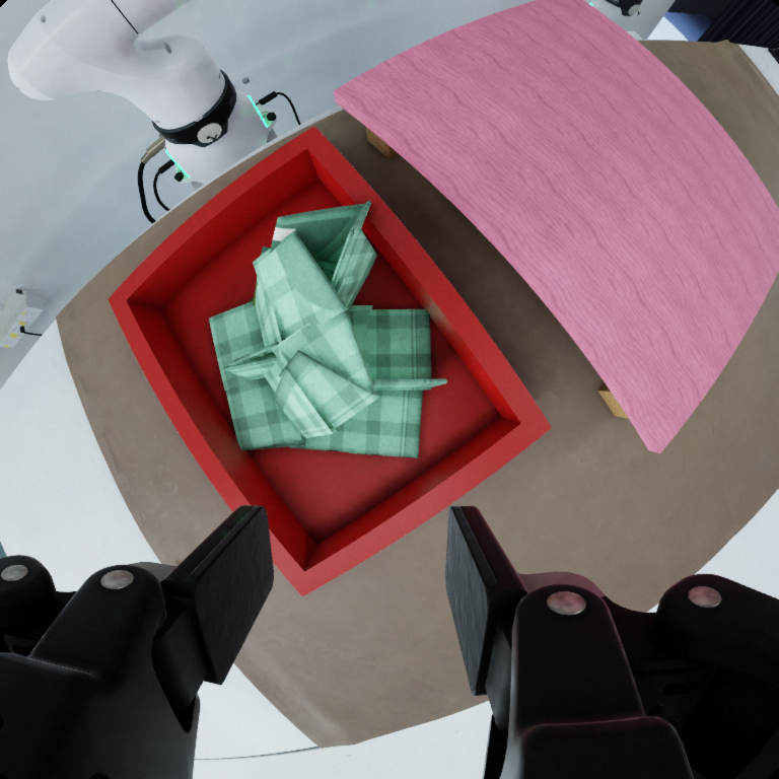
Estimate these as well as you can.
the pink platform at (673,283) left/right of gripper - right
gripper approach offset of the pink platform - 215 millimeters
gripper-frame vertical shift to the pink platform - up by 128 millimeters
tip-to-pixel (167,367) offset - left by 221 millimeters, up by 42 millimeters and forward by 261 millimeters
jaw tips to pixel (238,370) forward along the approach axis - 237 millimeters
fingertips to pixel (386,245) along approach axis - 261 millimeters
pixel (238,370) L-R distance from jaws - left by 127 millimeters
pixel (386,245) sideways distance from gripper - right by 5 millimeters
